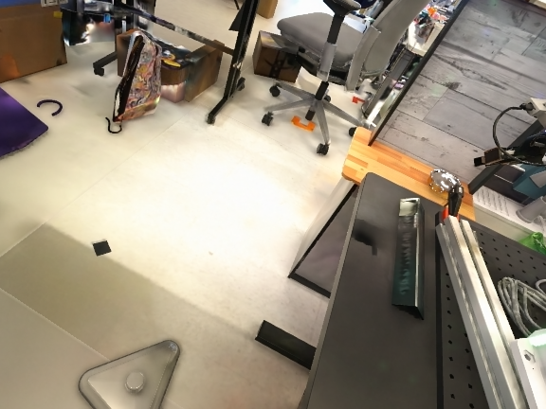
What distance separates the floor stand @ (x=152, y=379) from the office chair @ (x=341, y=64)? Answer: ~1625 millimetres
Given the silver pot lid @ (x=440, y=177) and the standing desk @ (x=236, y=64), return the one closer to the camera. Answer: the silver pot lid
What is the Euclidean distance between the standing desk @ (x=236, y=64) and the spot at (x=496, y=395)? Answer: ~1751 millimetres
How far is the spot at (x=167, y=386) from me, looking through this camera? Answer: ~954 millimetres
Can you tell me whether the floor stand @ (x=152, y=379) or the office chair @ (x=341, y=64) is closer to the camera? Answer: the floor stand
